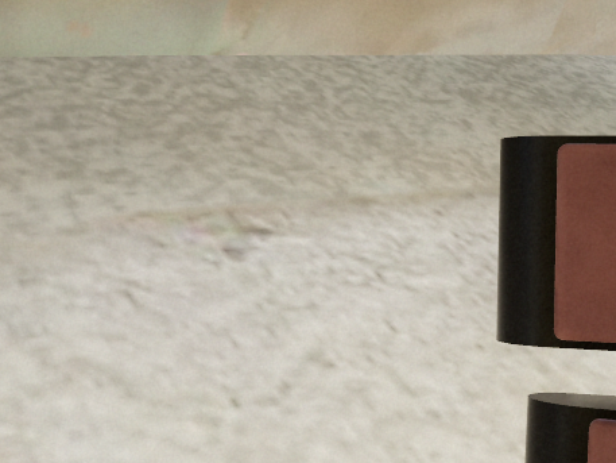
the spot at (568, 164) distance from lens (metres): 0.139
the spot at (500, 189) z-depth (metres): 0.149
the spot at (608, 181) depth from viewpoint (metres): 0.138
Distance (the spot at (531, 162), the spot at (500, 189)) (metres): 0.007
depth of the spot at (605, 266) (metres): 0.138
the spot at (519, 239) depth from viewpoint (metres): 0.144
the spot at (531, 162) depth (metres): 0.143
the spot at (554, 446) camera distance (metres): 0.139
